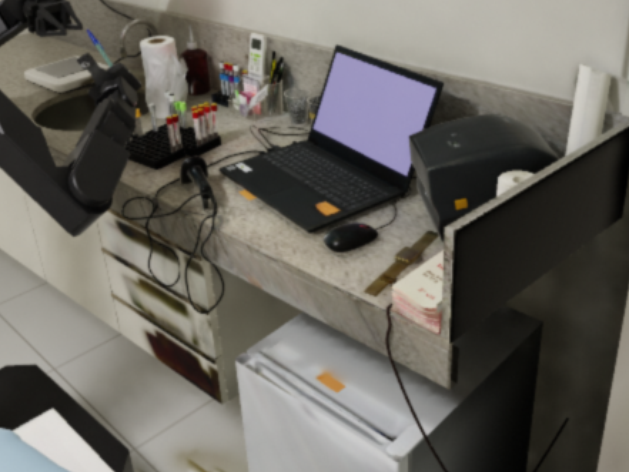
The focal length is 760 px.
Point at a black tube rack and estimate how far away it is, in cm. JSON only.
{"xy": [151, 151], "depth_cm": 182.6}
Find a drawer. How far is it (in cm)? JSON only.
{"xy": [176, 350], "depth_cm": 189.0}
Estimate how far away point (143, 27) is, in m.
2.397
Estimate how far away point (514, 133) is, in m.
1.414
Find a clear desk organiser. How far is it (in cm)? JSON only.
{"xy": [271, 101], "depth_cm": 202.2}
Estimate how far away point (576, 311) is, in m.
1.680
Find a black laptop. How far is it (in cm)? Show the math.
Pixel: (321, 188)
Edge pixels: (281, 215), (415, 72)
Span in pixels = √((415 − 281)² + (215 − 72)²) = 196 px
Actual span ≈ 41.7 cm
Distance = focal length × actual span / span in pixels = 760 × 41.7 / 196 = 161.7 cm
